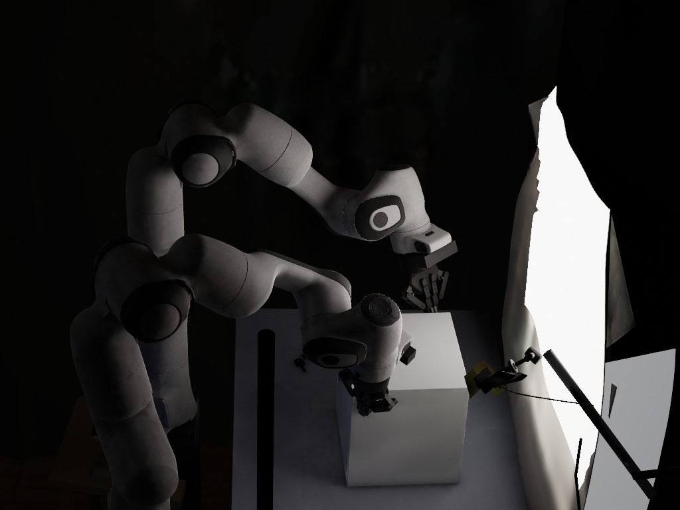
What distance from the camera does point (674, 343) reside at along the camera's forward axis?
3.020 m

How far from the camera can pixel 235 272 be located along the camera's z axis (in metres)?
2.448

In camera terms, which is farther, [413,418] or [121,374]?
[413,418]

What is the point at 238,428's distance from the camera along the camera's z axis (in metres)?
3.161

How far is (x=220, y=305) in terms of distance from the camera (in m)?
2.467

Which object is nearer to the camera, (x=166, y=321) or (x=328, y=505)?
(x=166, y=321)

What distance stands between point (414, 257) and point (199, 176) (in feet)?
1.711

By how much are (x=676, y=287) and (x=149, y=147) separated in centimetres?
106.7

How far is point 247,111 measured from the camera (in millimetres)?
2820

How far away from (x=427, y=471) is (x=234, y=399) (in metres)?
0.478

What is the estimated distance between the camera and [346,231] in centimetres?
302.1

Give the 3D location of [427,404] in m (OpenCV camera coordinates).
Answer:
(0.170, 0.292, 2.918)

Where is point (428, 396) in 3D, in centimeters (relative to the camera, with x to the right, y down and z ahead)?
(17.2, 27.5, 290.7)

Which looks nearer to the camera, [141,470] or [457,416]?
[141,470]

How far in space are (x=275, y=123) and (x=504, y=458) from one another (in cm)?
85.9

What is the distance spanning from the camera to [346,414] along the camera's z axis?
3006mm

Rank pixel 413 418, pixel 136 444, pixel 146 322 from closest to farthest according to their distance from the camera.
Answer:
pixel 146 322, pixel 136 444, pixel 413 418

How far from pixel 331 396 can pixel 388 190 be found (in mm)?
523

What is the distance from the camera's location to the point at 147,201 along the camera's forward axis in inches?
112.25

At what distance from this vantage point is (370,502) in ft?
9.804

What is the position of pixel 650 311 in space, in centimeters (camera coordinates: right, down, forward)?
(62.4, 11.4, 300.7)

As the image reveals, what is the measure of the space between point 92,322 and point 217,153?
49.7cm

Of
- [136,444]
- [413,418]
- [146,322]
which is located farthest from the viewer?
[413,418]
